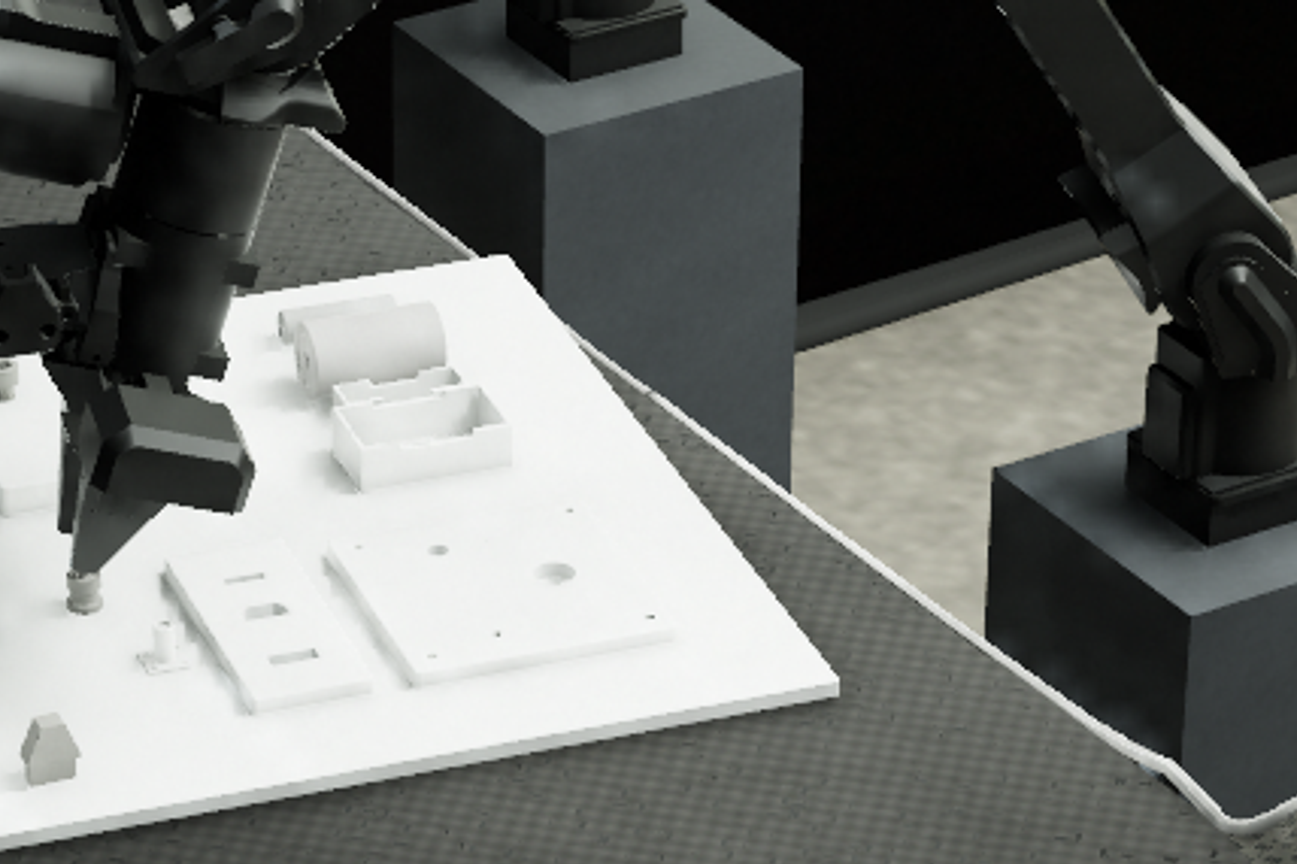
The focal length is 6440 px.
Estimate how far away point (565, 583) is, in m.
2.550
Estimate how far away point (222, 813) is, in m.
2.431
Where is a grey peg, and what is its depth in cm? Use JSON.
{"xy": [46, 759], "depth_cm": 242.8}
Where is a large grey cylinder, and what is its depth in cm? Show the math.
Position in the image: (371, 350)
Edges: (294, 363), (445, 333)
Apparent span = √((445 - 294)² + (363 - 333)²) = 154 px
Real span ≈ 6.5 cm
Distance = focal length × real span / apparent span = 6440 × 6.5 / 154 = 271.8 cm
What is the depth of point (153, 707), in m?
2.483
